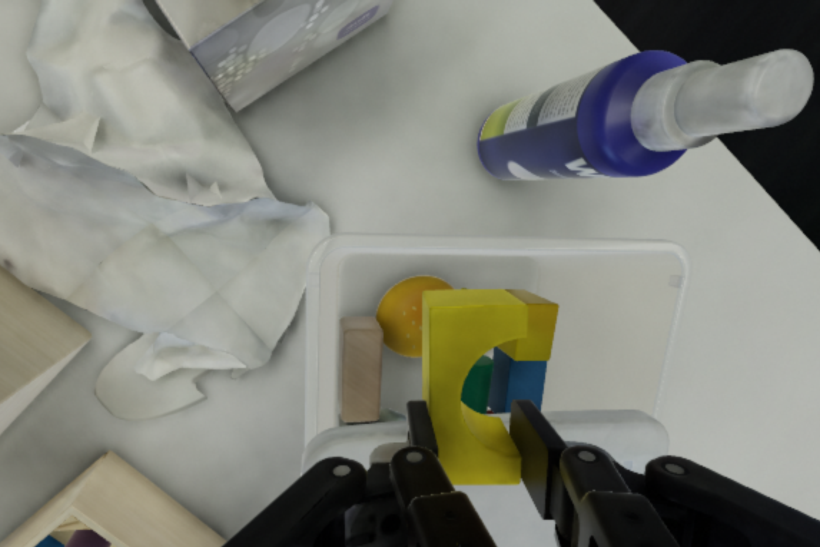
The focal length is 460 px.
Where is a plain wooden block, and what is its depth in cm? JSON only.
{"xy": [365, 357], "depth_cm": 30.5}
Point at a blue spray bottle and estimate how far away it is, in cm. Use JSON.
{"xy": [550, 120], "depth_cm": 22.4}
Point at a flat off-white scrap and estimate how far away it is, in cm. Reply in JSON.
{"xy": [146, 398], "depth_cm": 32.8}
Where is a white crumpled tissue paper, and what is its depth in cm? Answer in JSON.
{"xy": [148, 80], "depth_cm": 23.5}
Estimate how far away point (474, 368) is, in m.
0.329
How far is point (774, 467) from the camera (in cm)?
44.1
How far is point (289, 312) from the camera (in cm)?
31.7
